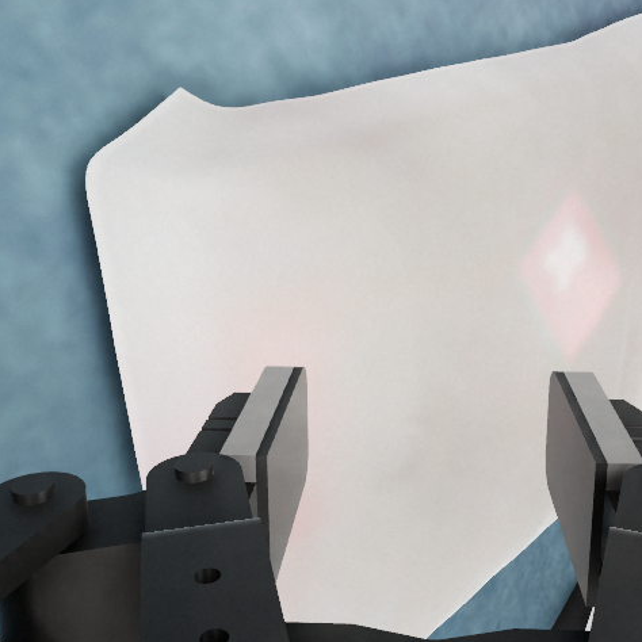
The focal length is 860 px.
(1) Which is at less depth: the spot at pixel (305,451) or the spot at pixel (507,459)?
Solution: The spot at pixel (305,451)
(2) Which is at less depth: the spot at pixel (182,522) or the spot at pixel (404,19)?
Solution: The spot at pixel (182,522)
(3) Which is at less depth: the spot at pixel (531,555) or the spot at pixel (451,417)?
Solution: The spot at pixel (451,417)
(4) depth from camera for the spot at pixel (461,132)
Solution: 28.8 cm
